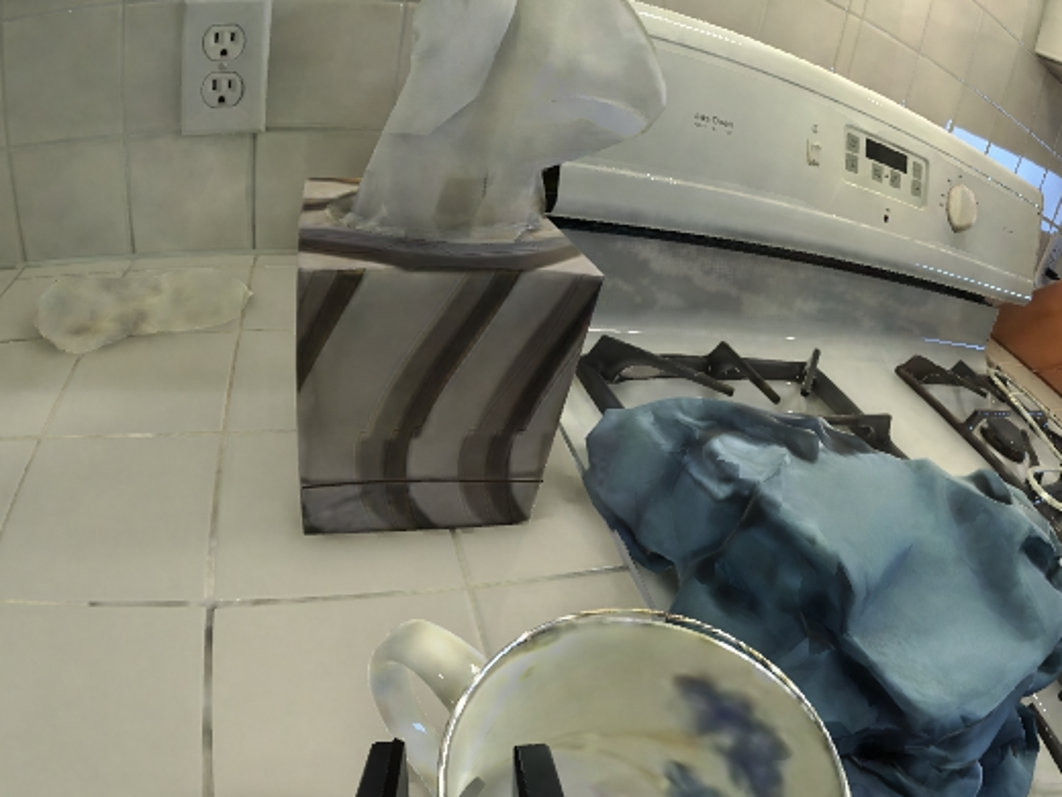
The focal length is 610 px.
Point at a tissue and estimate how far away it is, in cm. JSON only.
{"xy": [511, 43], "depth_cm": 17.0}
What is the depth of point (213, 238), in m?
0.48
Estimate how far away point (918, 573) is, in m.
0.19
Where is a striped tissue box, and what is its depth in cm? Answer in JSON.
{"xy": [462, 332], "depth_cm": 21.7}
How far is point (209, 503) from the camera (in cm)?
27.3
